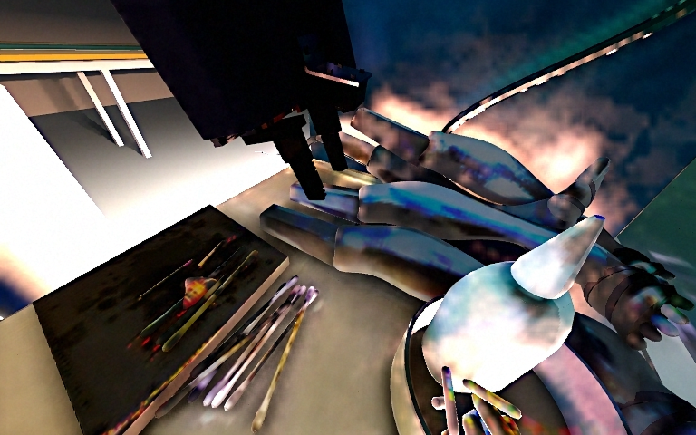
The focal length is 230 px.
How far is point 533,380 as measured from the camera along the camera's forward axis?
12.2 cm

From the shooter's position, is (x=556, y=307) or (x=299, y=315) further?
(x=299, y=315)

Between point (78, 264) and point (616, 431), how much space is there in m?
0.574

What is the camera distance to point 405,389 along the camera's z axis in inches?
3.64

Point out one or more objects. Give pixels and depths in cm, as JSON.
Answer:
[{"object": "model leg", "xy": [471, 169], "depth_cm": 19.4}, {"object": "white small bottle", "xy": [502, 342], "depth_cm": 8.1}, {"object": "cable", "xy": [616, 43], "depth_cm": 12.9}, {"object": "dark flat square board", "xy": [88, 349], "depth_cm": 11.6}, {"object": "swab", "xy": [211, 397], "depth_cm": 10.8}]

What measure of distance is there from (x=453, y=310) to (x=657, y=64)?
0.208 m

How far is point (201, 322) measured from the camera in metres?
0.130

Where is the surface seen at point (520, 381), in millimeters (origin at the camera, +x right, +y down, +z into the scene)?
(92, 87, 121)

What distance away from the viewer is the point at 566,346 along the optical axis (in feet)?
0.352

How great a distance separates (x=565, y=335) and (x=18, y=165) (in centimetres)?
52.4

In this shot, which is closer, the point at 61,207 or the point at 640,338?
the point at 640,338

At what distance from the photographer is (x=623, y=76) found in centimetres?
15.2

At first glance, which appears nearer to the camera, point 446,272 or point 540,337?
point 540,337

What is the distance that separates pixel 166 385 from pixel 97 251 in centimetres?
41.4

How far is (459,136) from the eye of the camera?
0.198 metres

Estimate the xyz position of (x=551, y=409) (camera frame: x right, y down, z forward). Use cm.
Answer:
(10.0, 9.5, 11.2)

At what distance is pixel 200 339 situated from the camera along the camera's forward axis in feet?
0.401

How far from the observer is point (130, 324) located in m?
0.126
